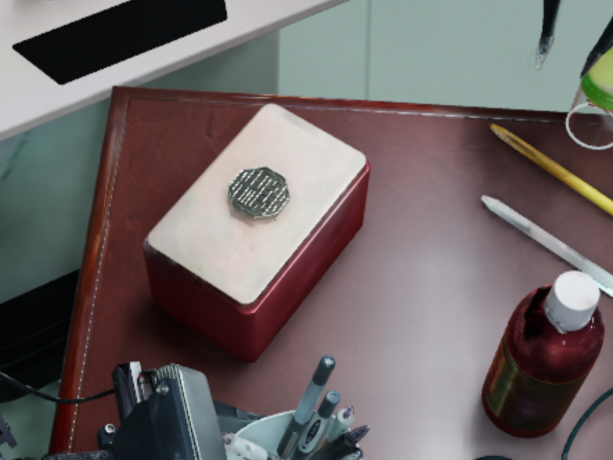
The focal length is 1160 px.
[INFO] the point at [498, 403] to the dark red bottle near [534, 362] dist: 3.3 inches
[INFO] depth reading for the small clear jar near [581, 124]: 36.9 inches
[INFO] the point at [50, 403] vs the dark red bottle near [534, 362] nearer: The dark red bottle near [534, 362]
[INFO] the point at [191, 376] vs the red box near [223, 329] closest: The point at [191, 376]
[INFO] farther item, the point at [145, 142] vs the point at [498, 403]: The point at [145, 142]
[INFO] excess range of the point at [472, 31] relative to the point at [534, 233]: 40.6 inches
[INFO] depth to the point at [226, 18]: 40.7 inches
